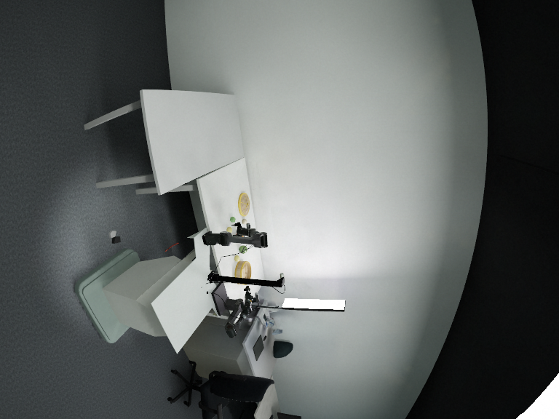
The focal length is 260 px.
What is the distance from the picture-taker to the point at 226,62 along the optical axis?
210.9 centimetres

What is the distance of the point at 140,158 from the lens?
6.651 feet

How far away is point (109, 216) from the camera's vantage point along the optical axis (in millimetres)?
1706

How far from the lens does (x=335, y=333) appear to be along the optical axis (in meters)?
2.91

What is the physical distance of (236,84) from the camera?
2.17 m

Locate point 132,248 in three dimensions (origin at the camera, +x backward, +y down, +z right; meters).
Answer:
(-1.934, 0.332, -1.251)

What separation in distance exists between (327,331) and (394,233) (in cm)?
153.4

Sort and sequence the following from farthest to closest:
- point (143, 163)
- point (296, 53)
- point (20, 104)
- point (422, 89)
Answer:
1. point (143, 163)
2. point (296, 53)
3. point (422, 89)
4. point (20, 104)

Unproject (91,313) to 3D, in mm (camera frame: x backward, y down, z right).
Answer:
(-1358, 730, -1315)

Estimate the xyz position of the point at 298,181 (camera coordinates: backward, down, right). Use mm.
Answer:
(-2348, -257, 177)

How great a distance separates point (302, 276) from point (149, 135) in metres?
2.09

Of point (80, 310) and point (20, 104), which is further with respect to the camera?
point (80, 310)

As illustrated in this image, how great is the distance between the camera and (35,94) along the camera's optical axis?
3.254 ft

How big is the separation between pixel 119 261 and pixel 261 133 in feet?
5.35

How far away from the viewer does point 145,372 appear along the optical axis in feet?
6.07

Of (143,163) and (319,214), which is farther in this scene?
(319,214)

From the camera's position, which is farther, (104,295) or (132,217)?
(132,217)

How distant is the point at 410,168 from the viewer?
6.603 feet

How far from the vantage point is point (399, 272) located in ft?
7.82

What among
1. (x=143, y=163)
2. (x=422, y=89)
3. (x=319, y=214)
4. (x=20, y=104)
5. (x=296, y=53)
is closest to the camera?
(x=20, y=104)

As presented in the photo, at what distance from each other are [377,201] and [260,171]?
1.12 m

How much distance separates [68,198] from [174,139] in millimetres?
882

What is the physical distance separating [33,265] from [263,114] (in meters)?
2.17
